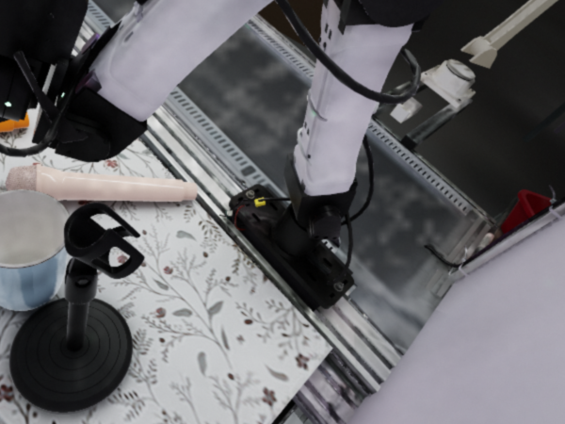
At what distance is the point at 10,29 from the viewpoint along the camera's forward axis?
0.757ft

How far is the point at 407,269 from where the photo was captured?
679 millimetres

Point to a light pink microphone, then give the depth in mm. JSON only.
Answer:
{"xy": [169, 188], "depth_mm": 532}

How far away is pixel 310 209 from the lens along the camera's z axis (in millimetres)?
462

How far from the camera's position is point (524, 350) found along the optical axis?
1.114 ft

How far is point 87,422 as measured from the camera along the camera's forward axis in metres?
0.363

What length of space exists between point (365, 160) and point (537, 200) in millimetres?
337

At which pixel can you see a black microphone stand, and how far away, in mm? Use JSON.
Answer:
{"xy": [73, 334], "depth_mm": 343}

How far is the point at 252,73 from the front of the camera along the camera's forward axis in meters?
0.849

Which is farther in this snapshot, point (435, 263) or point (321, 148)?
point (435, 263)

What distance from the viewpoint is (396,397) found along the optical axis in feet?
1.497

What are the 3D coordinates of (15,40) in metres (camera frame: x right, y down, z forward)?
(-0.171, -0.110, 0.237)

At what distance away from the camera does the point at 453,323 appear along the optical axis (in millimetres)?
526

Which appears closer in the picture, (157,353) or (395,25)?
(395,25)

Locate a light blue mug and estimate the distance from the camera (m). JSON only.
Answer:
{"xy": [26, 242], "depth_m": 0.403}

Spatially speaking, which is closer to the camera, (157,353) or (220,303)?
(157,353)

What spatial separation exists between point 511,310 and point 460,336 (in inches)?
2.63

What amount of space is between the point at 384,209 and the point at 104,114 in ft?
1.849

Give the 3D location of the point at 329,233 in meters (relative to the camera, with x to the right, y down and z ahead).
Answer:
(0.053, 0.025, 0.496)

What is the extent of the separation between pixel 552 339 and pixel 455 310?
250mm
